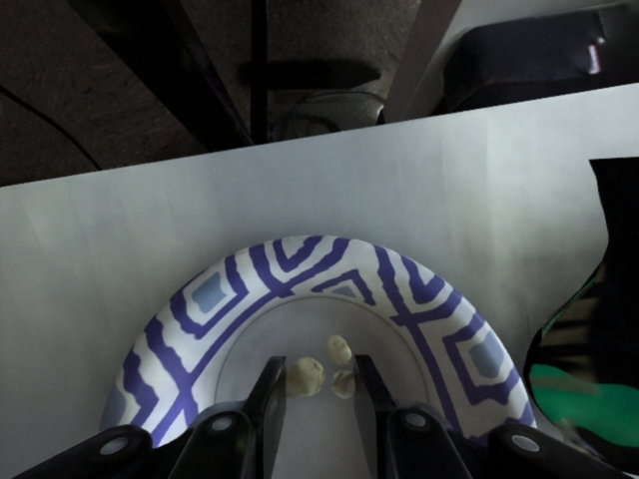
<question>Which one's further back, the popcorn at [305, 378] or the cord at [9, 94]?</question>
<answer>cord</answer>
<question>Which of the surface at [127, 346] or the surface at [149, 460] is the shorter distance from the camera?</question>
<answer>surface at [149, 460]</answer>
<question>the camera and the surface at [576, 342] more than 0.046 m apart? True or false?</question>
<answer>true</answer>
<question>Judging from the image, how far is the surface at [209, 242] from the surface at [127, 346] (m)? Just the number.</question>
<answer>0.065</answer>
<question>camera to the surface at [356, 351] distance pls
In m, please. Just the number.</question>
<answer>0.112</answer>
<question>What's the z-distance of the surface at [586, 430] from the camera (m)? Just the number.</question>
<answer>0.093</answer>
